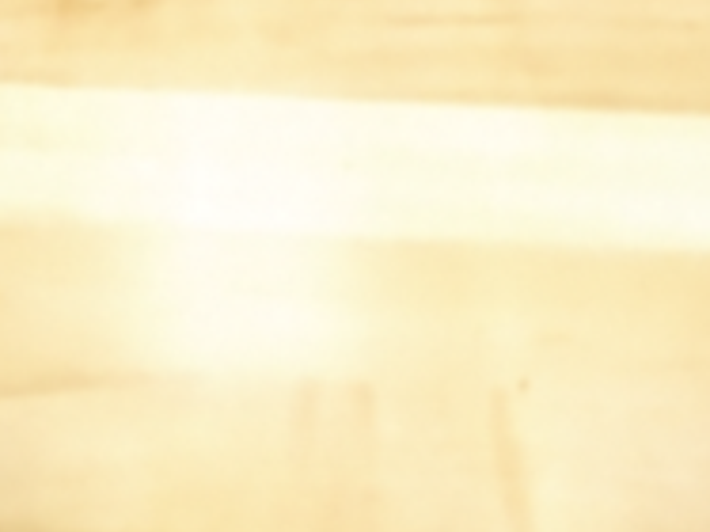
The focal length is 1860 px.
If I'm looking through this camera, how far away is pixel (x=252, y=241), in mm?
The camera sees pixel (x=252, y=241) at a depth of 309 mm.
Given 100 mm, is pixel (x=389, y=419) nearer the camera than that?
no
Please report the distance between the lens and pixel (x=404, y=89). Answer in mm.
The estimated depth of pixel (x=404, y=89) from the camera is 322 mm.
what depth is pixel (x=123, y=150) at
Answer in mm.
Measured from the camera, pixel (x=123, y=150) is 318 mm away.
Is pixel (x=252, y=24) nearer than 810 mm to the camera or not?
yes
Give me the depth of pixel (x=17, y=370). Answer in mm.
Pixel (x=17, y=370) sits 300 mm from the camera.
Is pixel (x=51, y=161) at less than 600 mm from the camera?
yes
